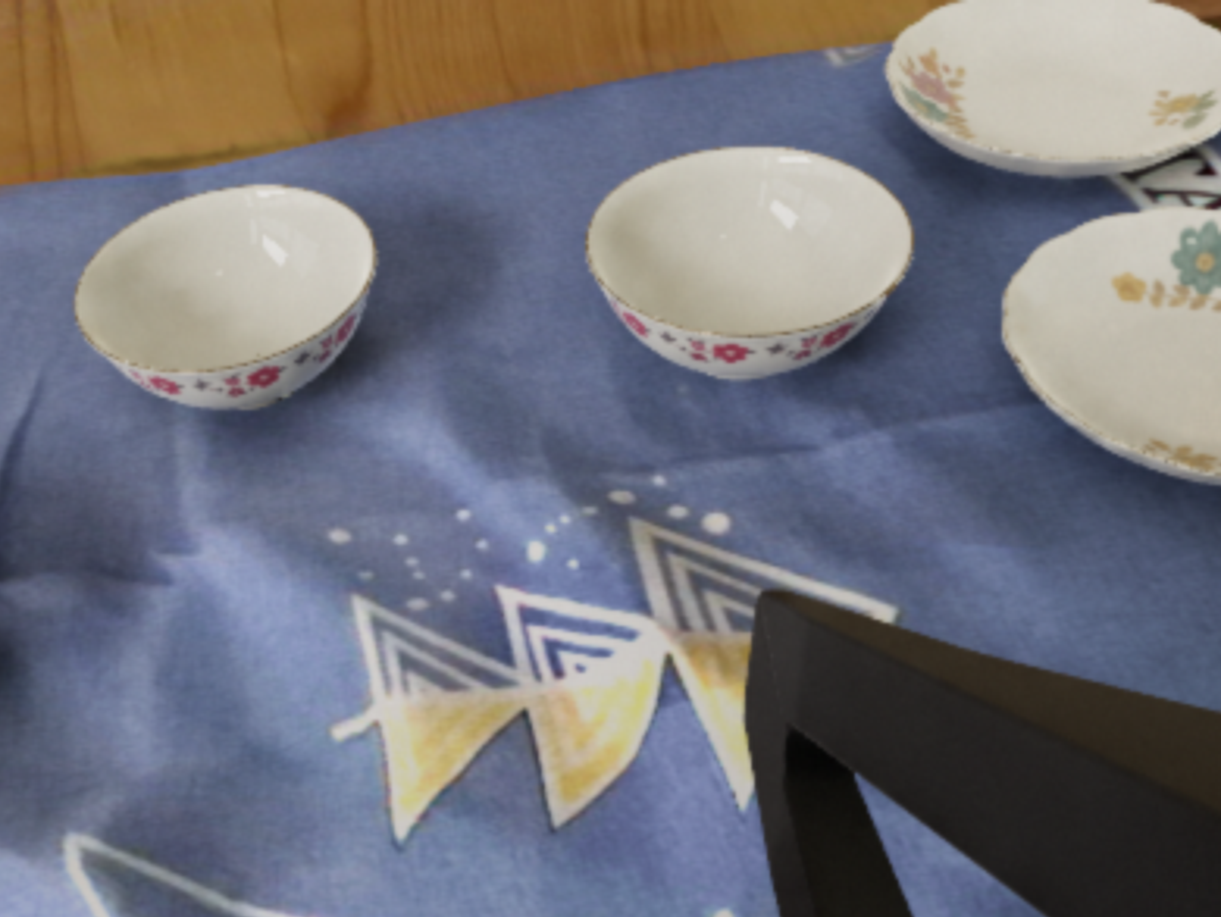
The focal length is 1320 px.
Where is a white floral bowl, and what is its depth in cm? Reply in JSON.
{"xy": [781, 220], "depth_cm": 40.9}
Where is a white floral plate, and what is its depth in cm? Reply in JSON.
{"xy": [1194, 295], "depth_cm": 38.5}
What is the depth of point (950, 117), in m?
0.46
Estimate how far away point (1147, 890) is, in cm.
5.9
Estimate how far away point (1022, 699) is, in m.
0.07
